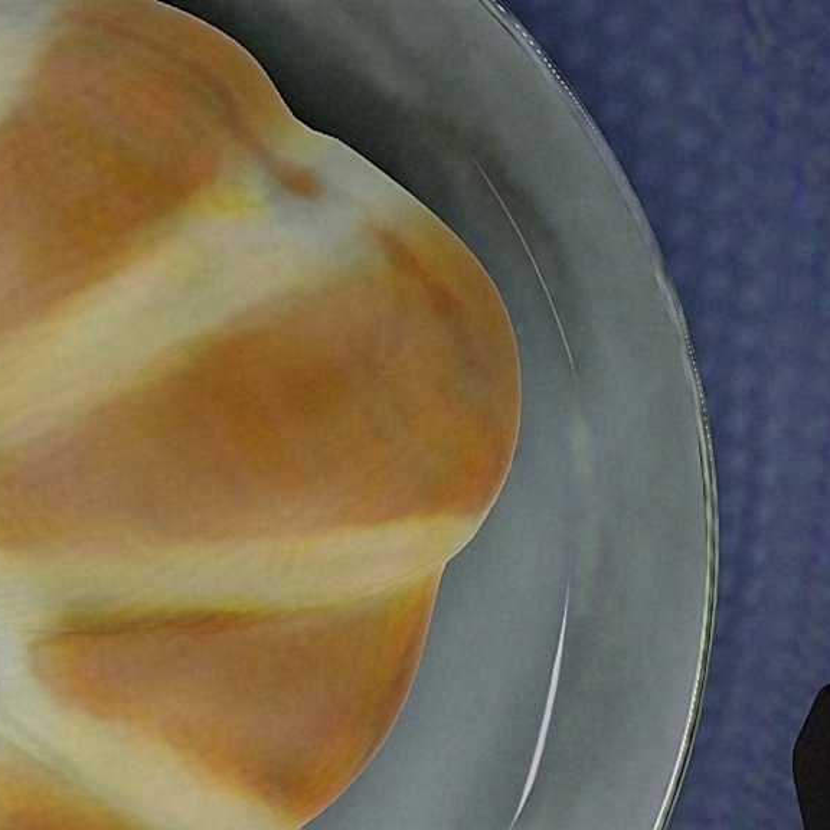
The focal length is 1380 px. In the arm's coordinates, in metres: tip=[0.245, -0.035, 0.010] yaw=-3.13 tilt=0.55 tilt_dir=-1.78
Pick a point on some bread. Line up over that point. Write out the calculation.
Bread: pixel (274, 509)
Where the gripper would land: (234, 609)
Gap right in the image ≈ 0.003 m
Gap up in the image ≈ 0.011 m
Image right, in the arm's axes = (cos(yaw), sin(yaw)) = (cos(-3.13), sin(-3.13)) = (-1.000, -0.012)
Image up, in the arm's axes = (-sin(yaw), cos(yaw)) = (0.012, -1.000)
Move = gap right × image right + gap up × image up = 0.003 × (-1.000, -0.012) + 0.011 × (0.012, -1.000) = (-0.003, -0.011) m
New position = tip + move = (0.245, -0.035) + (-0.003, -0.011) = (0.242, -0.046) m
Length of the move = √((-0.003)² + (-0.011)²) = 0.011 m
Lined up already (within 0.02 m)? 0.011 < 0.02, so yes
